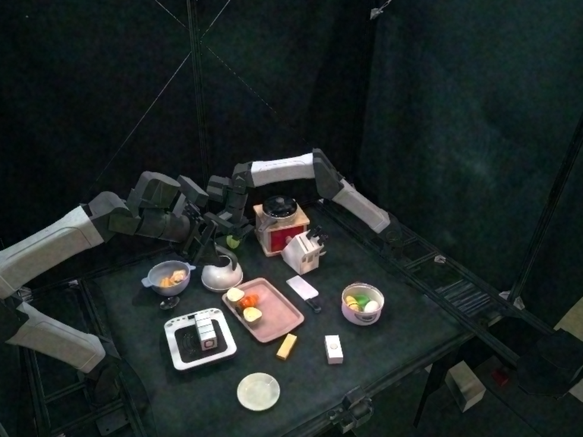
Of the toy cooker seen at <184, 326> and the toy black lid seen at <275, 203>, which has the smaller depth?
The toy cooker
Could you estimate how far the toy knife block seen at <302, 252> is from the camera?
1.30 m
What's the camera depth reading for the toy cleaver seen at <302, 287>?
1.31 m
